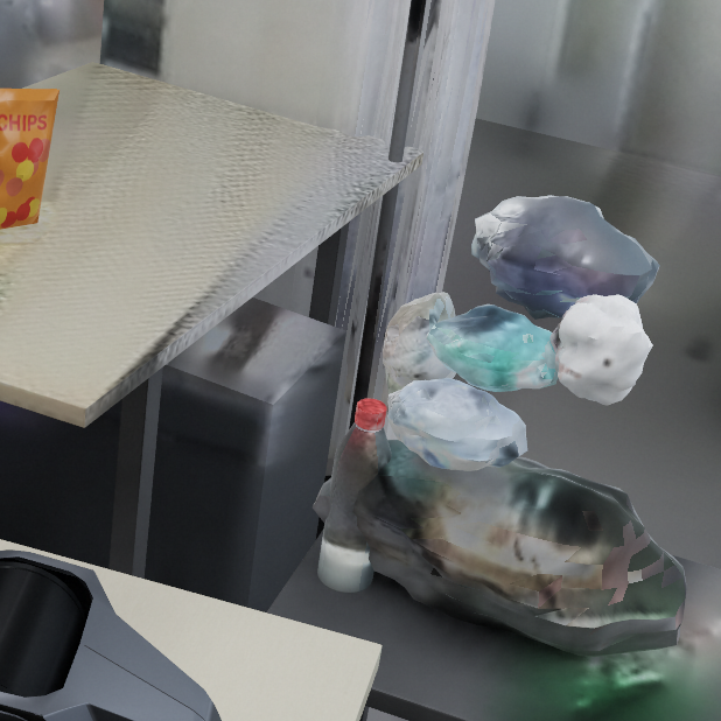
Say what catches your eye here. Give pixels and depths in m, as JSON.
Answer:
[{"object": "sack", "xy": [606, 580], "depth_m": 1.411}]

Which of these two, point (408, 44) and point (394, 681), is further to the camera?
point (408, 44)

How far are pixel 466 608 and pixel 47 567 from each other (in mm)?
945

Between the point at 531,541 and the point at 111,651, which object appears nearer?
the point at 111,651

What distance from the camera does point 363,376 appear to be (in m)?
2.584

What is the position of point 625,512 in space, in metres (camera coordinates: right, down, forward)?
(0.280, 0.160, 1.450)

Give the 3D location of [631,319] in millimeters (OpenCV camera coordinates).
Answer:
(266, -40, 1338)

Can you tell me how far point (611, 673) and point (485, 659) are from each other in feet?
0.444

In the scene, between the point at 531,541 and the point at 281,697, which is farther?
the point at 531,541

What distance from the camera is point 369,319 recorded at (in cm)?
253.0

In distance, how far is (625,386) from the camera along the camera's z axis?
1344 mm

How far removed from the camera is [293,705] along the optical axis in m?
1.147

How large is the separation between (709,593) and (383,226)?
1038 mm

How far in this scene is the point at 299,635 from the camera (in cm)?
122.6

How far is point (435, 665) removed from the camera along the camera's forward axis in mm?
1443

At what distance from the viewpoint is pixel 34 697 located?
0.515 m

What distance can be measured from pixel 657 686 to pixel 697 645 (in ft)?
0.315

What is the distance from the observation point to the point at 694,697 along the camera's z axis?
1.452m
